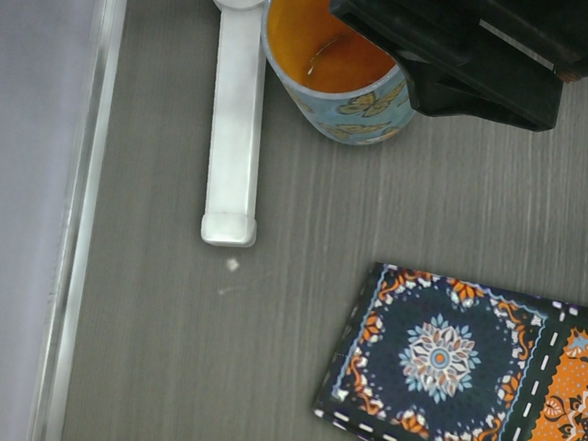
**Work out how far the point at <114, 334> is from the camera's viewpoint. [centimeters] Format: JSON**
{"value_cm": 54.8}

**What is the depth value of the point at <413, 210> (centimeters)? Format: JSON**
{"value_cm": 52.1}

**I want to know how far the point at <345, 151> is from the camera. [centimeters] Format: JSON**
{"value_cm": 53.5}

**Say the depth of the point at <549, 173>. [centimeters] Format: JSON**
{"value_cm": 50.8}

**What is the distance between the camera and the point at <509, 112> (centimeters)? Format: JSON**
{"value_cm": 31.5}

